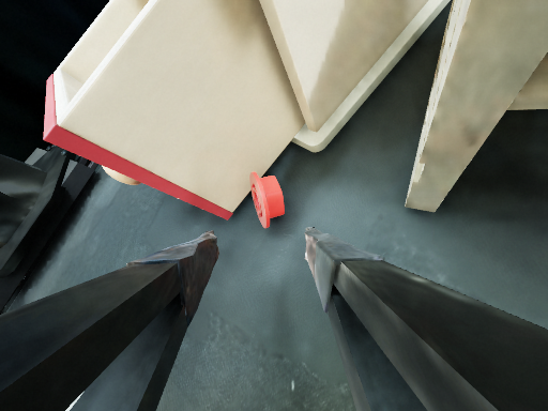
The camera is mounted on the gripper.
Q: Quick one: depth of pixel column 88, row 105?
[a] 63 millimetres
[b] 136 millimetres
A: [a]
Q: Distance between the red nut at column 265, row 197 and pixel column 88, row 105 please
[a] 34 millimetres
[b] 74 millimetres
A: [b]
Q: Find the depth of pixel column 89, row 113.
[a] 41 millimetres
[b] 154 millimetres
[c] 64 millimetres
[d] 99 millimetres
A: [c]
Q: What distance separates the red nut at column 265, row 197 from the camera?
[a] 101 millimetres
[b] 54 millimetres
A: [a]
Q: I need to know which of pixel column 184, row 35 and pixel column 279, row 395 is farther from the camera.
[a] pixel column 279, row 395
[b] pixel column 184, row 35
A: [a]
Q: Next: pixel column 486, row 141 or pixel column 219, row 1, which is closer to the camera?
[a] pixel column 486, row 141
[b] pixel column 219, row 1
A: [b]
Q: Taking 30 millimetres as the threshold, is pixel column 434, row 161 beyond it from the camera?
[a] No
[b] Yes
A: [b]
